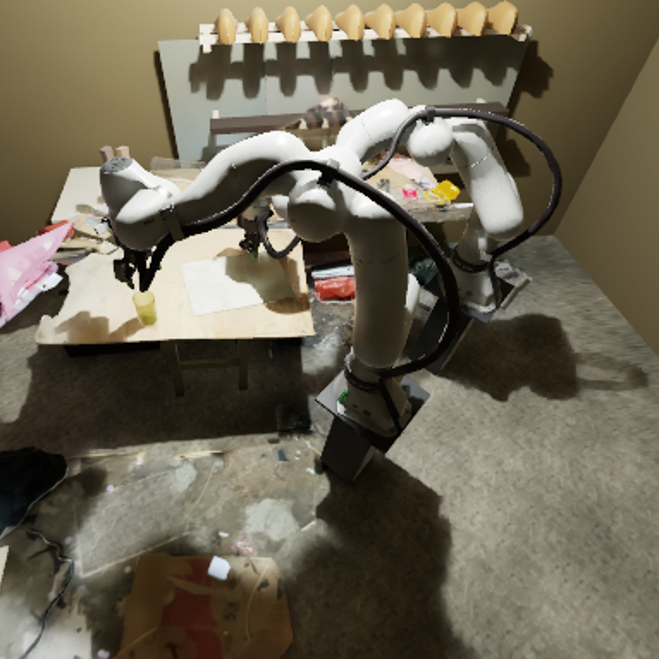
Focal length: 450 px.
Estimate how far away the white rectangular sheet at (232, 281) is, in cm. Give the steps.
Actual span ≈ 33.1 cm
Edge pixels: (187, 290), (283, 272)
Span in pixels = √((283 − 187)² + (290 − 272)²) = 98 px
Depth = focal length × actual span / span in pixels = 450 × 33.1 / 98 = 152.0 cm
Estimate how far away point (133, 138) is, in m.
1.848
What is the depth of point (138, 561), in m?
1.390
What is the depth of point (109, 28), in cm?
156.2
